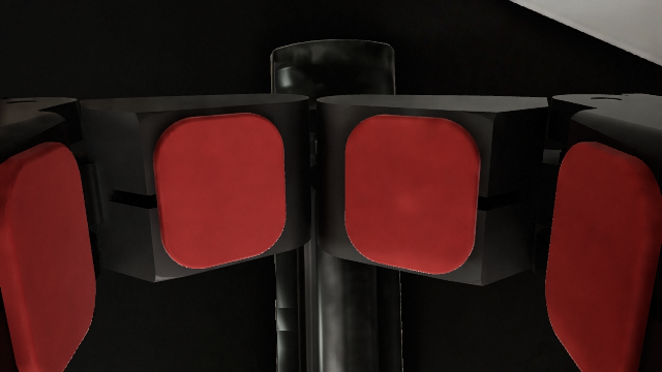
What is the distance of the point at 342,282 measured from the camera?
0.171 meters

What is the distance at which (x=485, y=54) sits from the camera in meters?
0.196

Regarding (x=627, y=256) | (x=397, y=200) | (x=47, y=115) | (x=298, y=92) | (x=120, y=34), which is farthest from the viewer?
(x=120, y=34)

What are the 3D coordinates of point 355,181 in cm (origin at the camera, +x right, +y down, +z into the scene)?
(0.6, -0.1, 11.4)

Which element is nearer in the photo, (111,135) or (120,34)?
(111,135)

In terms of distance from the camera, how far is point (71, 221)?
0.084m

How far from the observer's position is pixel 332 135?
0.385 feet

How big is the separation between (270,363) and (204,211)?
0.354 ft

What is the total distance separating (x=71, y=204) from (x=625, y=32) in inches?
7.52

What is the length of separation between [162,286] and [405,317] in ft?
0.319

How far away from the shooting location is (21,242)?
6.6cm

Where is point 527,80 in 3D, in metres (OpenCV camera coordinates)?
(0.076, -0.041, 0.195)

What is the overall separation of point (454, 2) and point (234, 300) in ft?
0.480

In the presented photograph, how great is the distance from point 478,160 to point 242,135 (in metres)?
0.051

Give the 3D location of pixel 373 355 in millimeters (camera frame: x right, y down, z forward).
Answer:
(15, 60, 176)

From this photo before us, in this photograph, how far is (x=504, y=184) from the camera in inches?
4.14

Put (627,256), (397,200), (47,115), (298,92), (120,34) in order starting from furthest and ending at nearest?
(120,34) > (298,92) > (397,200) > (47,115) > (627,256)

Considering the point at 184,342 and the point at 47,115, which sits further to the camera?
the point at 184,342

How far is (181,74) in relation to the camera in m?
0.204

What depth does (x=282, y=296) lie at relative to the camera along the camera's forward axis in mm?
190

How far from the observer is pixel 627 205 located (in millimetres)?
64

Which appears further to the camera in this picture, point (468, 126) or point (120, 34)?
point (120, 34)
